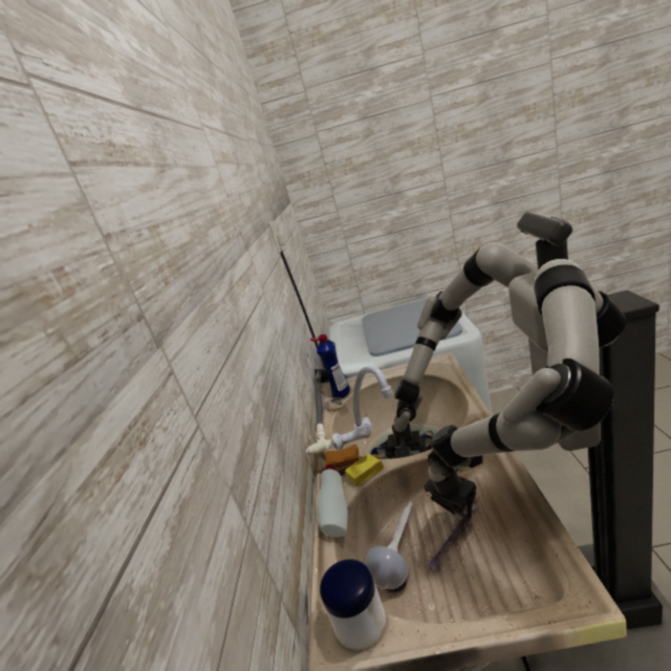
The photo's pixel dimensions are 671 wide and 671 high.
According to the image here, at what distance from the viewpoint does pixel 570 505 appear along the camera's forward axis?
1.914 metres

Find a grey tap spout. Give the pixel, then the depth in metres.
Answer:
(387, 392), 0.924 metres

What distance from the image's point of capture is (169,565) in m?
0.419

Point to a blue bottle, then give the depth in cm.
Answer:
[332,372], 148.0 cm

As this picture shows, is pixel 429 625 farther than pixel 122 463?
Yes

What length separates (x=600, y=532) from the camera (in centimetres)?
121.0

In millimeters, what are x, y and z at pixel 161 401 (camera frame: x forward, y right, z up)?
(485, -200, -75)

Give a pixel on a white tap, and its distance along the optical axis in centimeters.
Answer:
[337,442], 109.4 centimeters

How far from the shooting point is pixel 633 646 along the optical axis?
121.9 centimetres

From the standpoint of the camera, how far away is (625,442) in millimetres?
1030

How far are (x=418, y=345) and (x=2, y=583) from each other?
3.713 ft

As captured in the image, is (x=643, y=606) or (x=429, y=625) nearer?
(x=429, y=625)

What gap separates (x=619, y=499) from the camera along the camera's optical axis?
1.099 m

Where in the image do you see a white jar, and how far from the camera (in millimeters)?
(371, 623), 717 millimeters

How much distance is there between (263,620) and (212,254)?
24.09 inches

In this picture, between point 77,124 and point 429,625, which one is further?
point 429,625

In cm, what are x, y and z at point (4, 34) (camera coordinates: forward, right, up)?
(39.0, -30.6, 27.9)

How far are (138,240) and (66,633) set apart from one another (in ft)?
1.362

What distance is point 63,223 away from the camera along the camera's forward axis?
402 mm

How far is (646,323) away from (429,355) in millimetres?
539

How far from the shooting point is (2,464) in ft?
0.914

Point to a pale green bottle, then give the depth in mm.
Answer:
(326, 512), 969 mm
